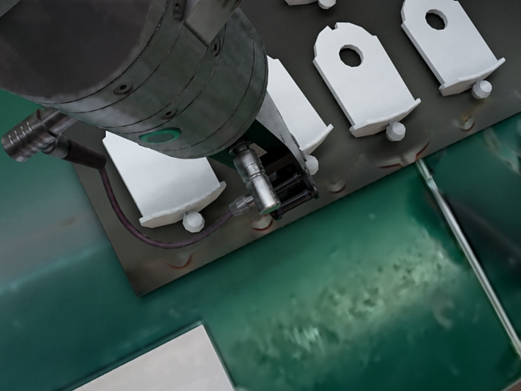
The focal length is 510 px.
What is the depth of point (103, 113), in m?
0.13
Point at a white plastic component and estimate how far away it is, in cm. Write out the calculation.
Pixel: (365, 98)
Endpoints: (324, 28), (401, 139)
Apparent size = sqrt((401 - 324)^2 + (139 - 28)^2) = 135 px
Actual size ≈ 9.9 cm
Depth = focal length * actual size / apparent size = 510 * 9.9 / 135 = 37.4 cm
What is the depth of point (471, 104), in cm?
39.7
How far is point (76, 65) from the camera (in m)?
0.11
